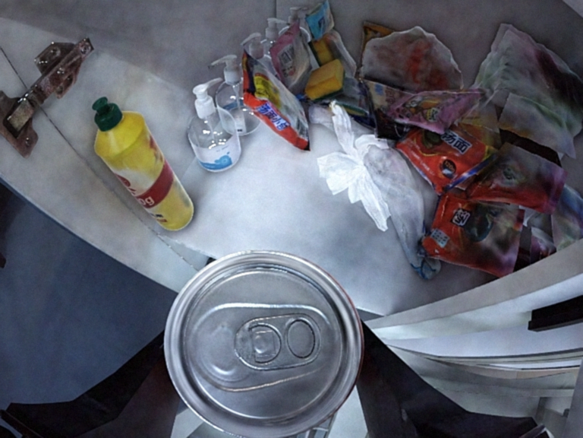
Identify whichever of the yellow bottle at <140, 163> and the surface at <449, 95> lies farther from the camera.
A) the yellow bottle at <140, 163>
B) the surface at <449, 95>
B
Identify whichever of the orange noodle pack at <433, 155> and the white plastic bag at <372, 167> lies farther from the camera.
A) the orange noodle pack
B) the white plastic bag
B
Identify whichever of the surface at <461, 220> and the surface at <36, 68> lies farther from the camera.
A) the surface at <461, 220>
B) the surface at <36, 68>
A
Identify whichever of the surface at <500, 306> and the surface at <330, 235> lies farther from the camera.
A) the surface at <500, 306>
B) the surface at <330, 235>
B
